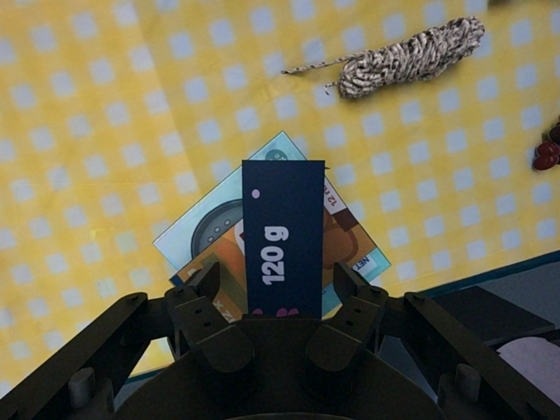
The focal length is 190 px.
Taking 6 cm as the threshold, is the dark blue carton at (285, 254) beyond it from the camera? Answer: yes
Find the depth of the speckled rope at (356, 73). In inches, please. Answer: around 8 in
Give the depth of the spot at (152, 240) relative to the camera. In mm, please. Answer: around 273 mm
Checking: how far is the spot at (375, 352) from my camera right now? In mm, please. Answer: around 79 mm
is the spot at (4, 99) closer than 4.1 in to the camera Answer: no
